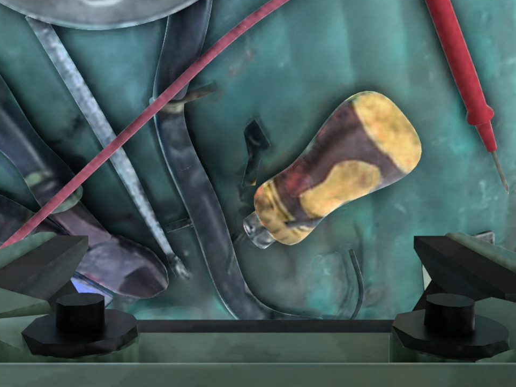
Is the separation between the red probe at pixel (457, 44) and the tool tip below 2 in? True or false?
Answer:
false
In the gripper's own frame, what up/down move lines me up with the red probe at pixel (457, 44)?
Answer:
up: 2.6 in
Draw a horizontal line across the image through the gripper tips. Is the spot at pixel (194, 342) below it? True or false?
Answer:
true
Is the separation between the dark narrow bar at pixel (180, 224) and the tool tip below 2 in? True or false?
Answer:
false
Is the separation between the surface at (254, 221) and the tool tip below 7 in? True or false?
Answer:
true
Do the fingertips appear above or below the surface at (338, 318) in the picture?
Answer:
above
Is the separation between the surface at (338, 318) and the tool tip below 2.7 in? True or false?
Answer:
false
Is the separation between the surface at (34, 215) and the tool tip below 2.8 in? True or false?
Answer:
false
